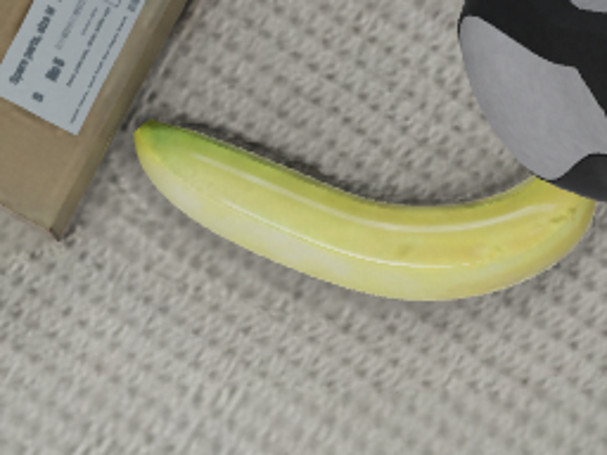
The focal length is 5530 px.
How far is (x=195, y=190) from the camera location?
7.199 feet

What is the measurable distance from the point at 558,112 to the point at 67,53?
14.13 inches

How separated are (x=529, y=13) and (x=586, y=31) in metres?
0.048

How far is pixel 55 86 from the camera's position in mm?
2169

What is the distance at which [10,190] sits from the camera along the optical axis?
2.166 metres

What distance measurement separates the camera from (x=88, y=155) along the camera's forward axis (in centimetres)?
216.8

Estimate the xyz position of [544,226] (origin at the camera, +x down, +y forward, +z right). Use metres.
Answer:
(0.000, 2.190, 0.095)

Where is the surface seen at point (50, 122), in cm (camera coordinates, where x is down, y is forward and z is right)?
(-4.1, 216.8, -9.9)

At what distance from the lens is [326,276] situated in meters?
2.201

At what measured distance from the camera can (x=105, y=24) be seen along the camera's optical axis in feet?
7.121

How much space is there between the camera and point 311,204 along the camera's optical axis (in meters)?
2.190

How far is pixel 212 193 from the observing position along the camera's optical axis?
219.2 cm

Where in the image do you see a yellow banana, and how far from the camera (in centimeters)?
(309, 212), 218.9 centimeters

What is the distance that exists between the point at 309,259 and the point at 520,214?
0.086m

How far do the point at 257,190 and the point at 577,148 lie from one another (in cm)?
34.4
